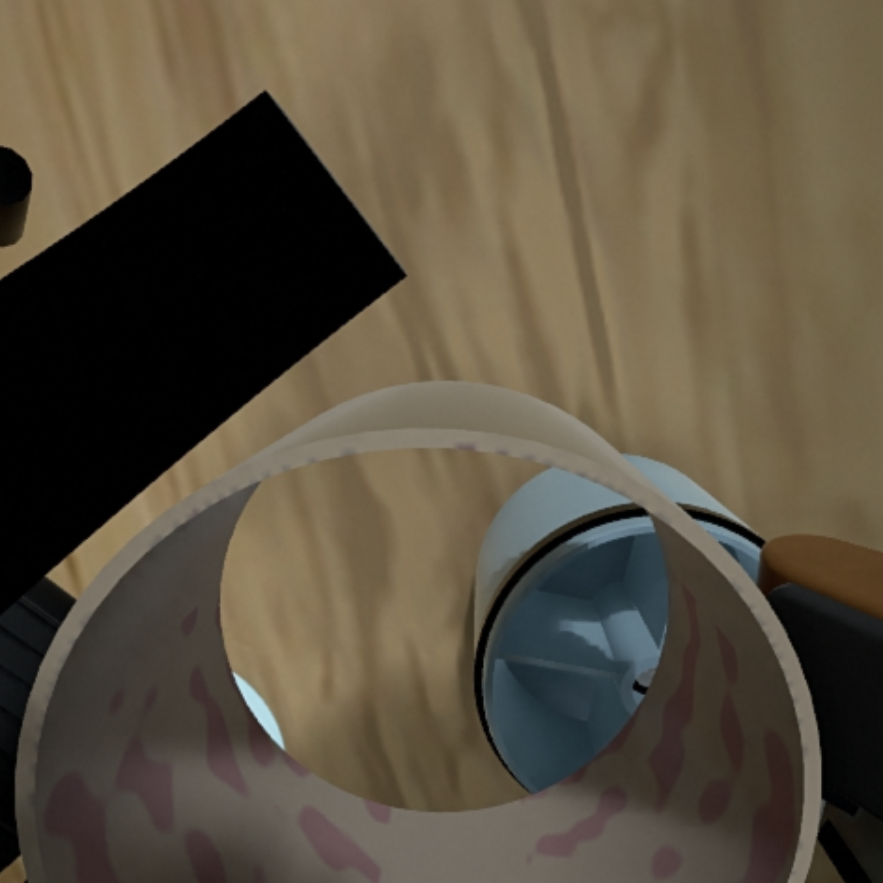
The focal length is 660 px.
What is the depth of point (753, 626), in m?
0.069
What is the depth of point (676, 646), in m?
0.110
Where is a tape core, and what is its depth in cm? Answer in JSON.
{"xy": [96, 790], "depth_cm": 7.5}
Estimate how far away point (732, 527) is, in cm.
13.5
